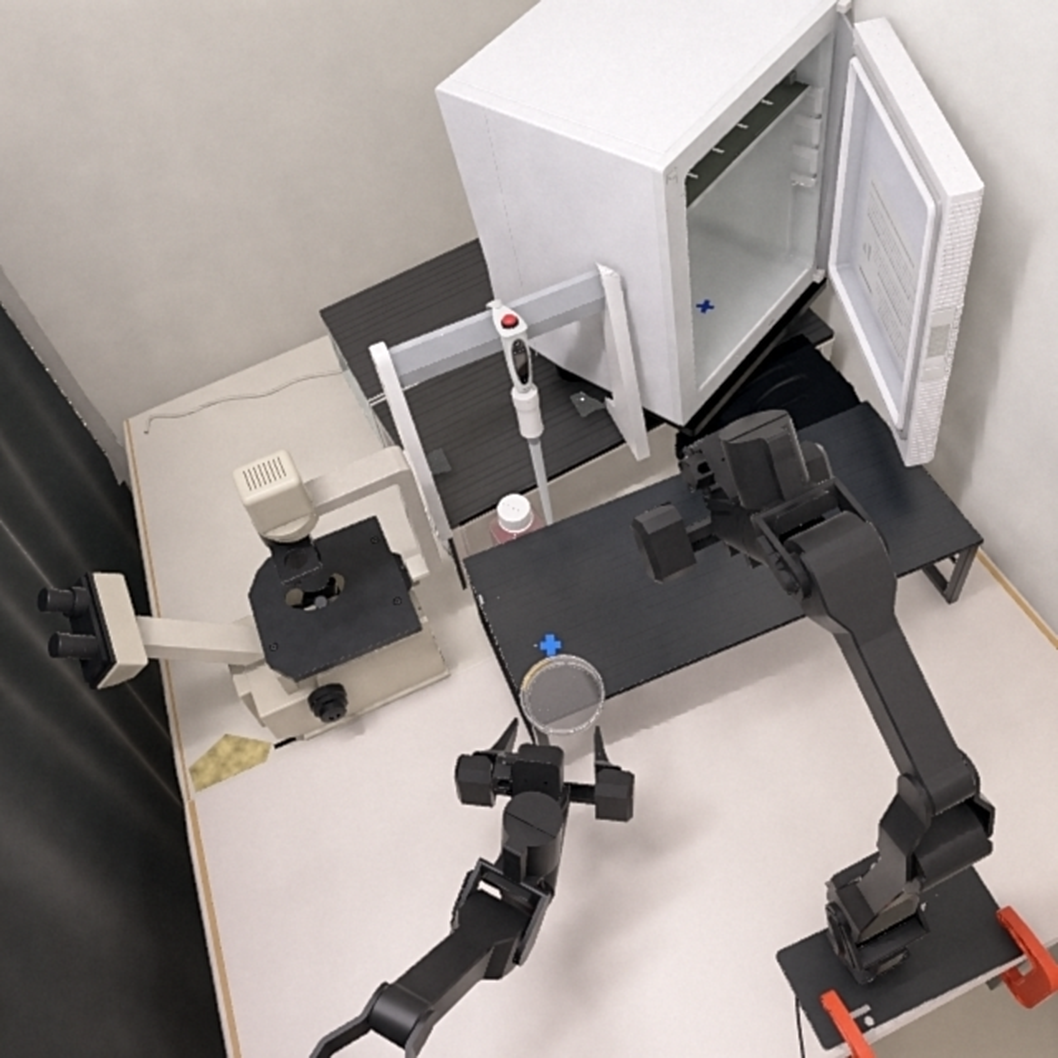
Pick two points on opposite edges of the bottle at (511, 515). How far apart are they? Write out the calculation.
Real size ≈ 4.9 cm
Edges: (504, 497), (519, 535)
Size in pixels = sqrt((519 - 504)^2 + (535 - 497)^2) = 41 px
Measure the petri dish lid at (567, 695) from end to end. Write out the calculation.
Real size ≈ 9.2 cm
Edges: (521, 695), (604, 695)
Size in pixels = 604 - 521 = 83 px
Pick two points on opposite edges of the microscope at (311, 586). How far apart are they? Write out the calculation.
Real size ≈ 40.3 cm
Edges: (89, 686), (433, 532)
Size in pixels = sqrt((433 - 89)^2 + (686 - 532)^2) = 377 px
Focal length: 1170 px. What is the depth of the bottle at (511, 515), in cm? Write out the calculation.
Depth = focal length * real size / size in pixels = 1170 * 4.9 / 41 = 139.8 cm
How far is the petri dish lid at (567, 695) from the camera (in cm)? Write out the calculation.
Depth = focal length * real size / size in pixels = 1170 * 9.2 / 83 = 129.7 cm
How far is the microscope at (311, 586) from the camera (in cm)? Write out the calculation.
Depth = focal length * real size / size in pixels = 1170 * 40.3 / 377 = 125.1 cm
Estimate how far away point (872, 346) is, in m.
1.41
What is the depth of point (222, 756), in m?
1.47
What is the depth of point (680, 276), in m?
1.26
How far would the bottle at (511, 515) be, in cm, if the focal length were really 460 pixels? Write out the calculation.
Depth = focal length * real size / size in pixels = 460 * 4.9 / 41 = 55.0 cm
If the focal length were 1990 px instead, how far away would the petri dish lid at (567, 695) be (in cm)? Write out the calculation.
Depth = focal length * real size / size in pixels = 1990 * 9.2 / 83 = 220.6 cm
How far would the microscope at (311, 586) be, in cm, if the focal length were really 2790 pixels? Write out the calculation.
Depth = focal length * real size / size in pixels = 2790 * 40.3 / 377 = 298.2 cm
